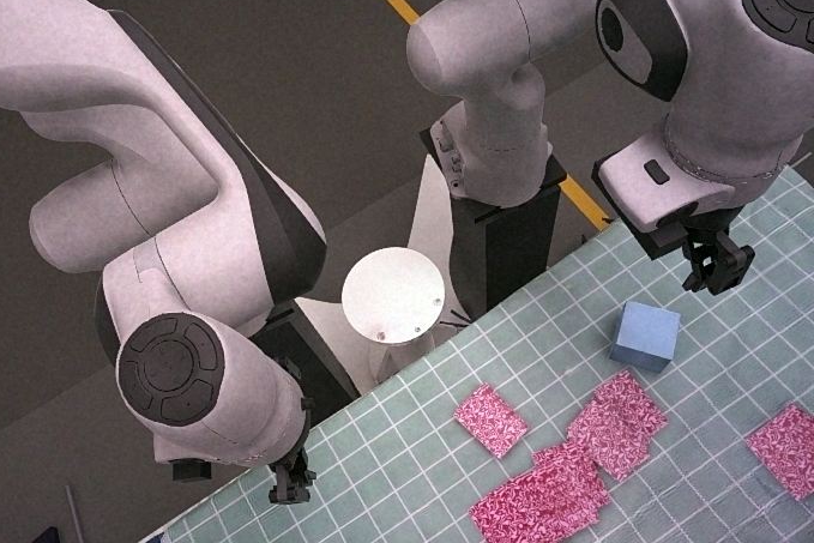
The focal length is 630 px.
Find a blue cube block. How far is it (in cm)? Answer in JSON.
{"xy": [655, 342], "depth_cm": 84.7}
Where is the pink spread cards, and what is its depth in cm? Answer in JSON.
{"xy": [574, 458], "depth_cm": 85.9}
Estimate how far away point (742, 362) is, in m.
0.880
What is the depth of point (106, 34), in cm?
45.6
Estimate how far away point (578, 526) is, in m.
0.824
